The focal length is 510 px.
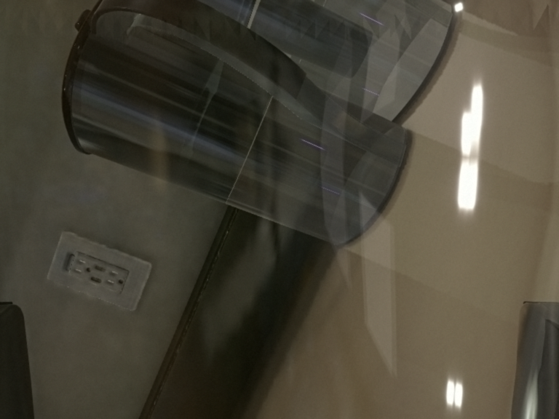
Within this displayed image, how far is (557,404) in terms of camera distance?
59 mm
